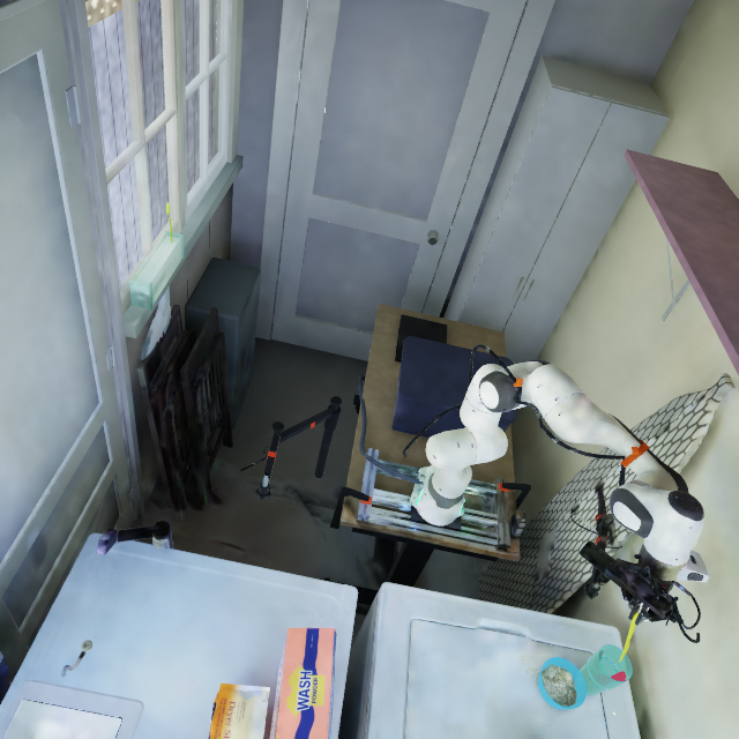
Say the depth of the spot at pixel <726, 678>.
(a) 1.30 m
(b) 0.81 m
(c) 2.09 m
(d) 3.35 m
a
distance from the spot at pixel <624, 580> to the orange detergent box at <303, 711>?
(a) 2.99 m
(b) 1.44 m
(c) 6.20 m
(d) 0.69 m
d
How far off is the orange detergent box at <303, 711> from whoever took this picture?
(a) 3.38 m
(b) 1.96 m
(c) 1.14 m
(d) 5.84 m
c
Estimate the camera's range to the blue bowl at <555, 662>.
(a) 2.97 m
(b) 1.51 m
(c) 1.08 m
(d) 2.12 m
b
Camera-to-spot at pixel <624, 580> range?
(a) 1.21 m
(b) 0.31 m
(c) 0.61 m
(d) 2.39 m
a
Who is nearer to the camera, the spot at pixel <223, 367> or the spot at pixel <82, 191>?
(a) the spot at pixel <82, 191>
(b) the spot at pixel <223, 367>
a
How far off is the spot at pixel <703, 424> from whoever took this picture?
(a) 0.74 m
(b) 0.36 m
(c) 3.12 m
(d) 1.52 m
d
